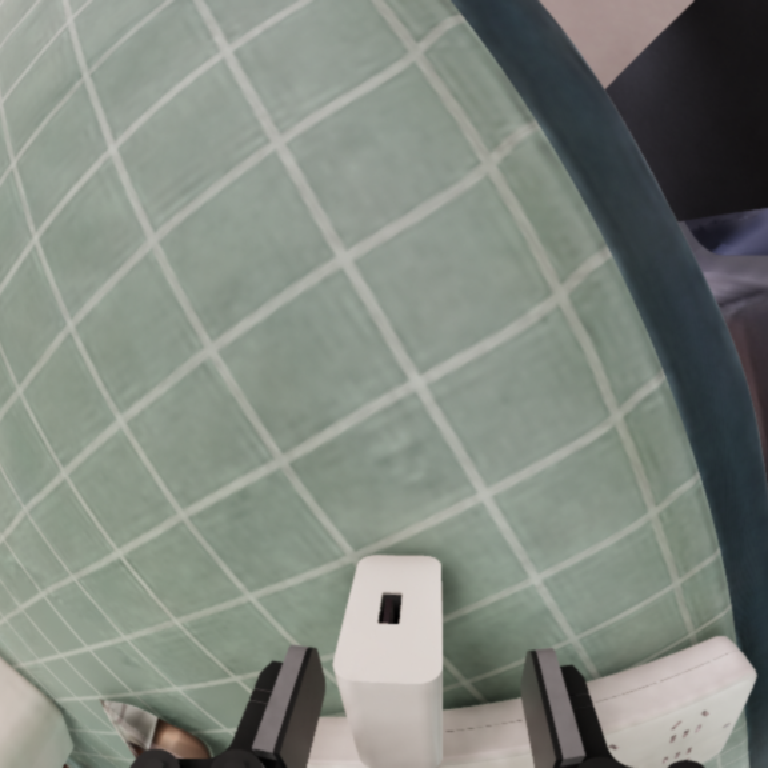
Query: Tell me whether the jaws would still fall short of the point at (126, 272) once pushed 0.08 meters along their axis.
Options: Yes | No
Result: No
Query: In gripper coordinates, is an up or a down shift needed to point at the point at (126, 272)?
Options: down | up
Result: up
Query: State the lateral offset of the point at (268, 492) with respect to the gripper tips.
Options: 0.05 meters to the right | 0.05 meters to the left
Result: 0.05 meters to the left
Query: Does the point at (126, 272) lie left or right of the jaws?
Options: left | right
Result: left
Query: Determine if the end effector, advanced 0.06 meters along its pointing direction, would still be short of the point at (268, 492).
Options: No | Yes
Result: No
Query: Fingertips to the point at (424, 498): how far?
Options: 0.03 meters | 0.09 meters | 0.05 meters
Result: 0.05 meters
